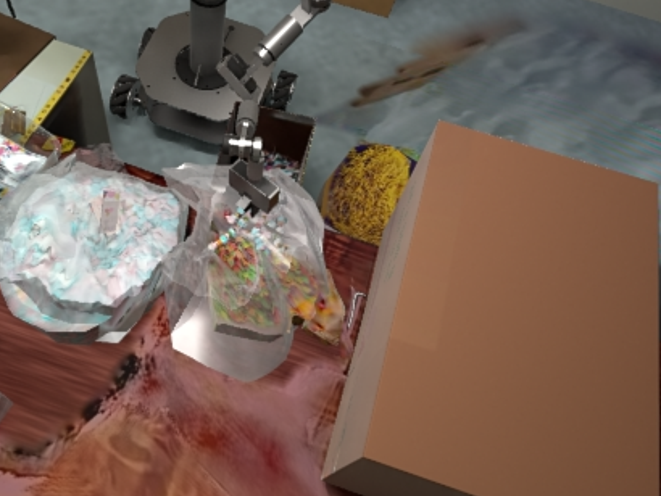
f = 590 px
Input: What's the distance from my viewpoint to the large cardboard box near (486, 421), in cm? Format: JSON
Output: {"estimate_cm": 106}
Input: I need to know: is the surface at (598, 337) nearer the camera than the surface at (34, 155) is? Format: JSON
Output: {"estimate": true}
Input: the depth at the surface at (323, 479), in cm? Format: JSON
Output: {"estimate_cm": 145}
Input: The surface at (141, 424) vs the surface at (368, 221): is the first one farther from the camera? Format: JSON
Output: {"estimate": false}
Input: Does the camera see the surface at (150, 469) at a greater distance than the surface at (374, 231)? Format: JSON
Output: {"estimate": false}
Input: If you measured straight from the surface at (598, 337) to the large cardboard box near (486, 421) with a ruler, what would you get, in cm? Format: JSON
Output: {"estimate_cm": 28}
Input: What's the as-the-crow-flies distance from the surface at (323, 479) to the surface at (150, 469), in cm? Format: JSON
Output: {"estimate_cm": 42}
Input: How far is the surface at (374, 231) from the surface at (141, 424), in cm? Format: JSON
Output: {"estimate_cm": 114}
